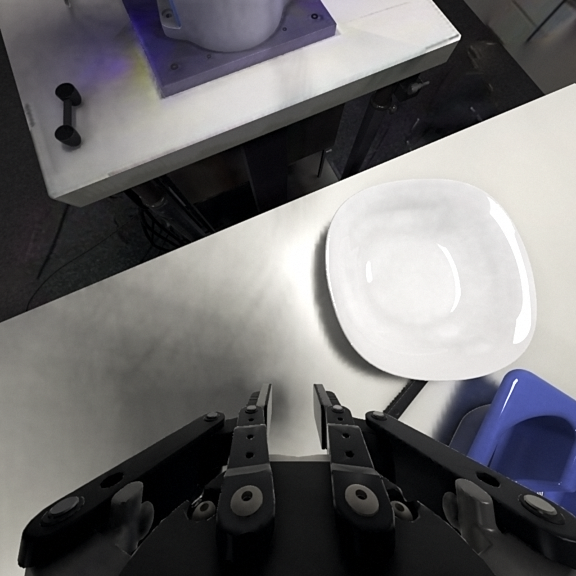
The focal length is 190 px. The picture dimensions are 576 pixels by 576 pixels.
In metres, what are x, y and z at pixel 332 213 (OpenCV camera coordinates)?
(0.058, -0.097, 0.245)

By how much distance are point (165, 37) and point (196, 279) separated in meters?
0.330

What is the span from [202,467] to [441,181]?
1.033 feet

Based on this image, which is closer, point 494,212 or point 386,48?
point 494,212

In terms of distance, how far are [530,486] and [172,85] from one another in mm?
579

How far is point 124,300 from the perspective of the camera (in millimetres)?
226

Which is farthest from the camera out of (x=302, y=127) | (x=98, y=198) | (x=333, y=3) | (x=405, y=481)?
(x=302, y=127)

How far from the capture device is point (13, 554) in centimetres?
18.5

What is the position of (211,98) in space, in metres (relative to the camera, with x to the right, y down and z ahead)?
(-0.101, -0.251, 0.248)

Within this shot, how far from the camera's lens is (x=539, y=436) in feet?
0.588

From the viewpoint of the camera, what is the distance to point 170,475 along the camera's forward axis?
0.213 ft

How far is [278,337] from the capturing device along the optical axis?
0.218 meters

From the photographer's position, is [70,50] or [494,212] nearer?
[494,212]

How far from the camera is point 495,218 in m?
0.205

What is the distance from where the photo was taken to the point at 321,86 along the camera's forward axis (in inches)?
9.88

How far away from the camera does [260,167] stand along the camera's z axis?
0.407 m

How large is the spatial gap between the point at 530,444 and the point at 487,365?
0.290 feet

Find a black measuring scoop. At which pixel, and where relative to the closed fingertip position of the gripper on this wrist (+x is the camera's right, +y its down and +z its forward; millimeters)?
(67,91), offset (-289, -334, 104)

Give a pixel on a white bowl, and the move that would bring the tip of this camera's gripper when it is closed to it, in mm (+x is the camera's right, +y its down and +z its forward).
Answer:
(437, 286), offset (175, -83, 85)
